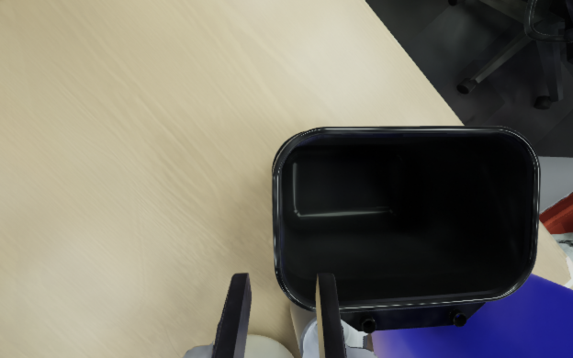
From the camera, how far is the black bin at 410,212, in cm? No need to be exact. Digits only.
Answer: 33
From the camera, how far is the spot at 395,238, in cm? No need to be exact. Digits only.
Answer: 30
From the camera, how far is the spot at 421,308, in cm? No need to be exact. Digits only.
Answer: 19
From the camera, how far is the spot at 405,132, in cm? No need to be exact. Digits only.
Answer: 17
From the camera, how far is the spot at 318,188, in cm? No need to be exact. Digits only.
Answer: 33
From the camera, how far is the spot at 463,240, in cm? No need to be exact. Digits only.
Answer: 25
